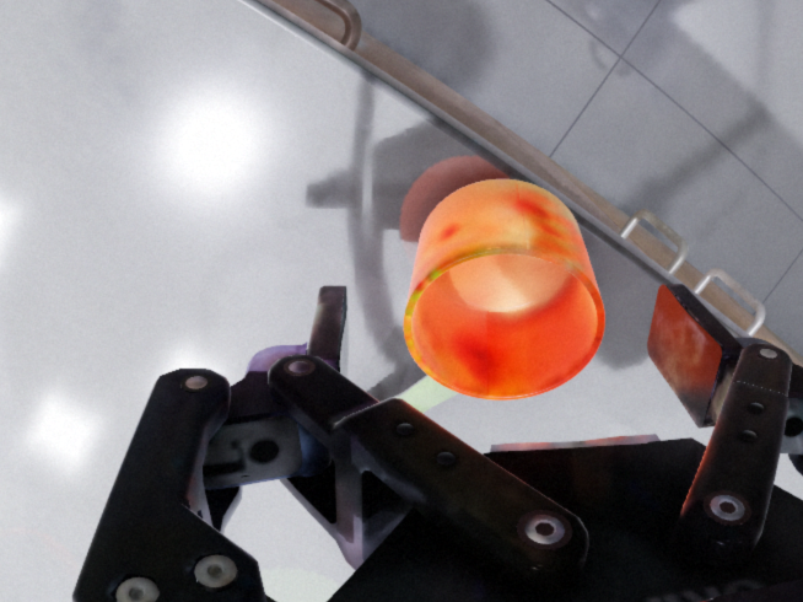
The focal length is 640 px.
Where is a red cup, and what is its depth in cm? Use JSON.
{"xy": [515, 240], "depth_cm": 16.1}
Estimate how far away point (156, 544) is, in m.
0.071
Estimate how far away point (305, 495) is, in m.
0.111
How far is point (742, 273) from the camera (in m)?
1.209
